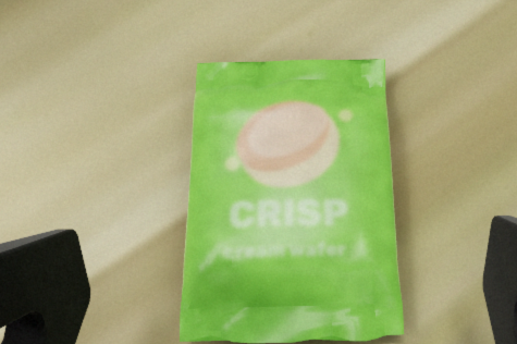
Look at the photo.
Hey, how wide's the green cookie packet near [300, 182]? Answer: About 5 cm
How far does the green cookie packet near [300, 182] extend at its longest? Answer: About 7 cm
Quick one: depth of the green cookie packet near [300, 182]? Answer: About 12 cm
